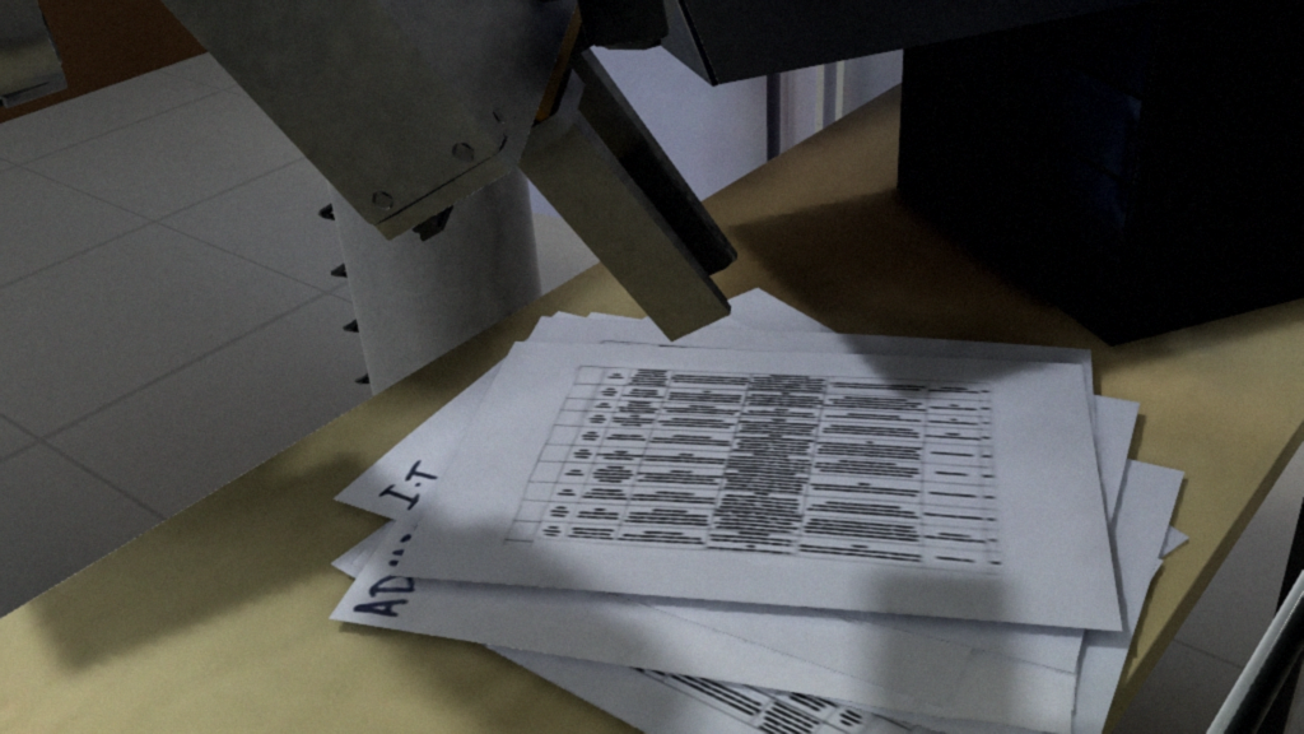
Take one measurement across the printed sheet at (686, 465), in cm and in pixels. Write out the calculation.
Physical span ≈ 33.0 cm
Opposite edges: (457, 448), (1102, 498)
Apparent span = sqrt((1102 - 457)^2 + (498 - 448)^2) = 647 px
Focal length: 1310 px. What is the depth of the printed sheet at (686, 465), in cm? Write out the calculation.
Depth = focal length * physical span / apparent span = 1310 * 33.0 / 647 = 66.8 cm
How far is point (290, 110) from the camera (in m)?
0.314
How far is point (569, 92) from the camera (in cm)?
36.6
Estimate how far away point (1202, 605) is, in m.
1.663
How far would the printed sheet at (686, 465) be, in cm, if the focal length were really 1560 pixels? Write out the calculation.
Depth = focal length * physical span / apparent span = 1560 * 33.0 / 647 = 79.6 cm
